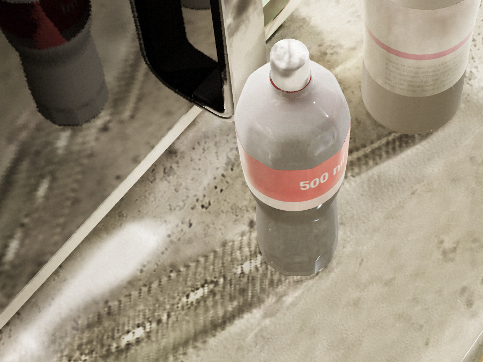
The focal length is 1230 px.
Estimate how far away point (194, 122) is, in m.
0.821
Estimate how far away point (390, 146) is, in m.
0.806
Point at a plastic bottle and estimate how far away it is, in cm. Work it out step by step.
Pixel: (272, 137)
Edges: (242, 171), (346, 165)
Span in the image = √((346 − 242)² + (171 − 165)²) = 104 px
Actual span ≈ 5.6 cm
Distance = focal length × actual span ÷ span in the image = 1230 × 5.6 ÷ 104 = 66.2 cm
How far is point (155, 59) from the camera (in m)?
0.695
